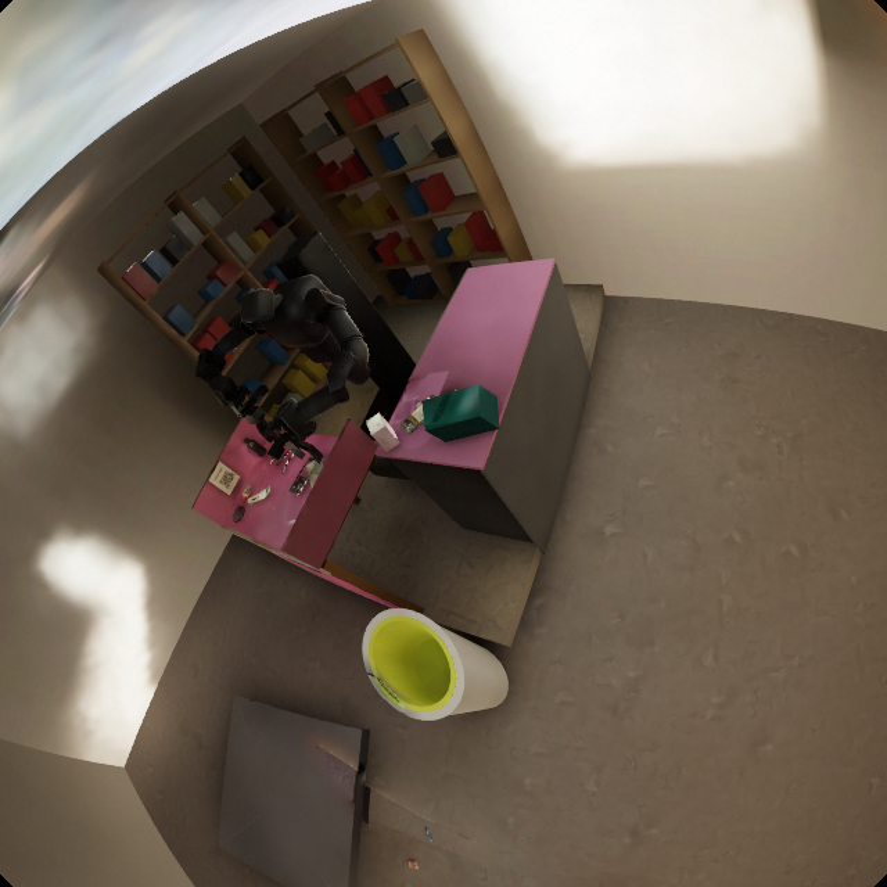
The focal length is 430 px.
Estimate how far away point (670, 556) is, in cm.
163.2
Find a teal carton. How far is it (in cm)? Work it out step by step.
Position in the image: (474, 415)
Opposite edges: (424, 422), (497, 404)
Size in pixels = √((497 − 424)² + (422 − 404)²) = 75 px
True size ≈ 24.6 cm
Depth = focal length × true size / size in pixels = 430 × 24.6 / 75 = 141.0 cm
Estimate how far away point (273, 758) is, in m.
1.761
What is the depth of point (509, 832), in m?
1.235
